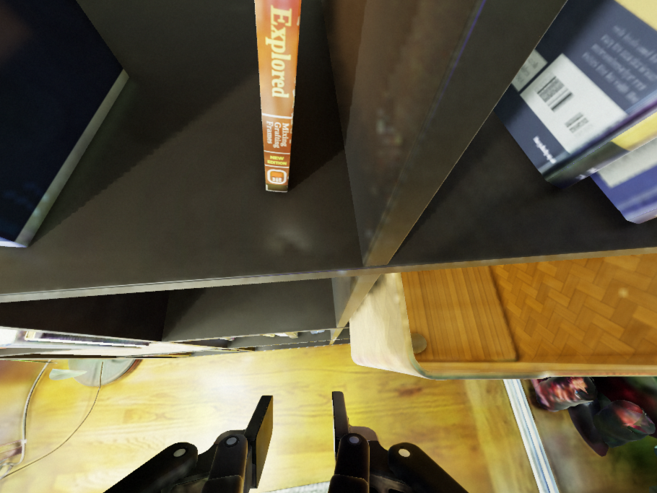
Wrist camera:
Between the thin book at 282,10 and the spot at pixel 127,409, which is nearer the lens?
the thin book at 282,10

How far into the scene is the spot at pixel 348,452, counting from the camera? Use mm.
Depth: 92mm.

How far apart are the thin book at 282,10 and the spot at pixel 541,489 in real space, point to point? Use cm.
Close to 157.1cm.

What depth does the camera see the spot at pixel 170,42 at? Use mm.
Roughly 255mm from the viewpoint.

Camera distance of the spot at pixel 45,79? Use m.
Looks like 0.164m.

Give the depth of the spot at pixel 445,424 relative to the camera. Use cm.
103.6cm.

